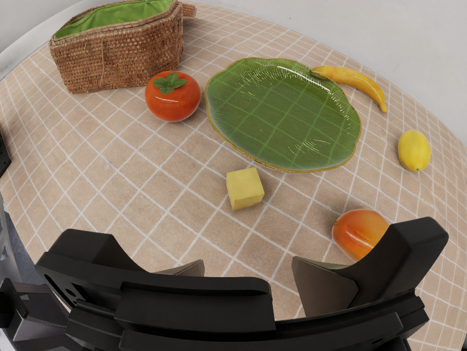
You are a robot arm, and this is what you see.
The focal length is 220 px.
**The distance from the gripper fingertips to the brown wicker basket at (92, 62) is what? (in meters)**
0.383

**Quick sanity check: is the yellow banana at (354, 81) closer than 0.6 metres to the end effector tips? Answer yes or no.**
yes

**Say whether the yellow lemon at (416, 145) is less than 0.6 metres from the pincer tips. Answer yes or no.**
yes

